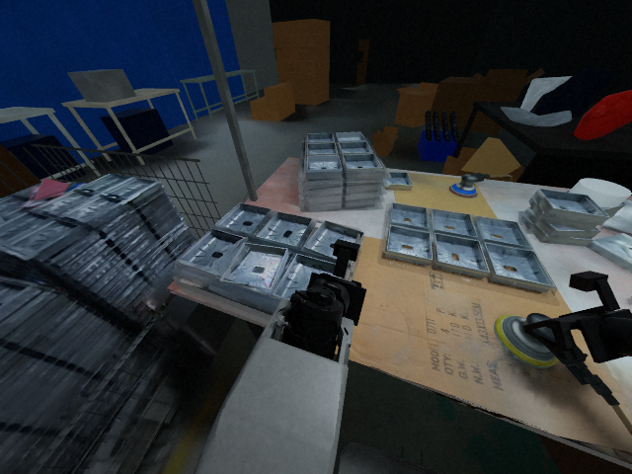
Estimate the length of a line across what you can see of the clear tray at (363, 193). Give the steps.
Real size ~ 35.2 cm
Edges: (299, 193), (385, 190)
Size in the image = sqrt((385 - 299)**2 + (193 - 190)**2) = 86 px
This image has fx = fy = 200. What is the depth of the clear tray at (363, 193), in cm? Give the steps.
Distance from the camera = focal length * real size / size in the image = 200 * 35.2 / 86 = 81.9 cm
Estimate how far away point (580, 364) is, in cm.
37.8
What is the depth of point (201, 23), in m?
0.55
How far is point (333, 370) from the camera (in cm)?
17.9
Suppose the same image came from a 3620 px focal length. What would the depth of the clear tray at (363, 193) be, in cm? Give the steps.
Distance from the camera = focal length * real size / size in the image = 3620 * 35.2 / 86 = 1481.7 cm
